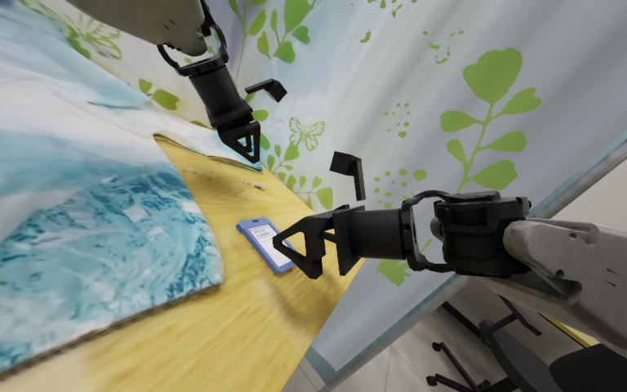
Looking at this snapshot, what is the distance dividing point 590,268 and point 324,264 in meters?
0.294

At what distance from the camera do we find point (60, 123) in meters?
0.280

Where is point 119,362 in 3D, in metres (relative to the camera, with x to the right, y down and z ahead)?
(-0.139, 0.119, 0.135)

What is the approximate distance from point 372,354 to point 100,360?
2.034ft

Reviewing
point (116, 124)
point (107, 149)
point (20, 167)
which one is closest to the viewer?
point (20, 167)

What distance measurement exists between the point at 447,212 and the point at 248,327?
0.228 metres

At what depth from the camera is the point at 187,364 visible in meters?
0.153

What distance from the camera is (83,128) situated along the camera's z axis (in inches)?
11.76

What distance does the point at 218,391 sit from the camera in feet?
0.491

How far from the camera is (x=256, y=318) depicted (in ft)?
0.689

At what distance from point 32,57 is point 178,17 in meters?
0.323

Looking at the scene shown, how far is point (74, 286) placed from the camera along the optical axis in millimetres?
148

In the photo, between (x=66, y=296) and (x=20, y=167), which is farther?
(x=20, y=167)

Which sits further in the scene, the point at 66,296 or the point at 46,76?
the point at 46,76

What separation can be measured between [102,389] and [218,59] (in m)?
0.343

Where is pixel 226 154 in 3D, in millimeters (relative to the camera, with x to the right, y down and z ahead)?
(-222, -105, 483)

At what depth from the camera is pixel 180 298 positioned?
18.2cm

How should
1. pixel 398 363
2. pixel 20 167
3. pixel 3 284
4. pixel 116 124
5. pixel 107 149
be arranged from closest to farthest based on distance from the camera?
pixel 3 284 < pixel 20 167 < pixel 107 149 < pixel 116 124 < pixel 398 363

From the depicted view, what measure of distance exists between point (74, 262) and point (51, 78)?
362 millimetres

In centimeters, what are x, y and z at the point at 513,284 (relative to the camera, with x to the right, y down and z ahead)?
(18.2, 8.1, 17.2)

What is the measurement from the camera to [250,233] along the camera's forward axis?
298 millimetres

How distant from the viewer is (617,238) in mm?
141

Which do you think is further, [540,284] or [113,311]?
[540,284]
